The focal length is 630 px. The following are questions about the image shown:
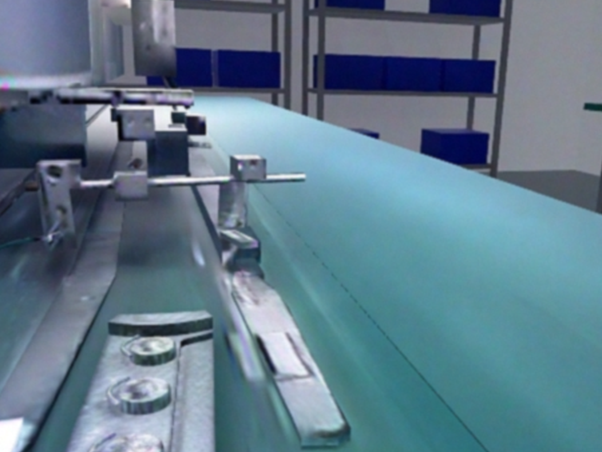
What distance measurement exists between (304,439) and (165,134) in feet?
0.697

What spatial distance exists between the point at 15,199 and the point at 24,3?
0.241 metres

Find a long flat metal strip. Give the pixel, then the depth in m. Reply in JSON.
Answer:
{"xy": [103, 233], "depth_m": 0.416}

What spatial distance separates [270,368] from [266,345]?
0.77 inches

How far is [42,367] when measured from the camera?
0.762 ft

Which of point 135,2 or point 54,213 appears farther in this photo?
point 135,2

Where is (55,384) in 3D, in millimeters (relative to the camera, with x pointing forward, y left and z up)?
(219, 83, -54)

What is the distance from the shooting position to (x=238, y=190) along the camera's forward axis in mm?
347

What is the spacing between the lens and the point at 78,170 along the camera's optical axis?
328 mm

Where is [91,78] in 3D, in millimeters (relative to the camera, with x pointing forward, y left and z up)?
(365, 117, 83)

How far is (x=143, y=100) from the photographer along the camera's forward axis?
1.135ft

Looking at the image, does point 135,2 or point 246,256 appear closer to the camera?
point 246,256

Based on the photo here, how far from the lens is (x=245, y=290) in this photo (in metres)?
0.308

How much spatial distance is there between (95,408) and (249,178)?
0.175m

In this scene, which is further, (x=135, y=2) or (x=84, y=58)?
(x=135, y=2)

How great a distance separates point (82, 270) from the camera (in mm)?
341

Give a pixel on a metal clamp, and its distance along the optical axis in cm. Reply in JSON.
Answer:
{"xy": [234, 187], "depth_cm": 34.8}

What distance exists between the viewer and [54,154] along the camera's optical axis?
347 millimetres

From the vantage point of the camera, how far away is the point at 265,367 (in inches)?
9.20
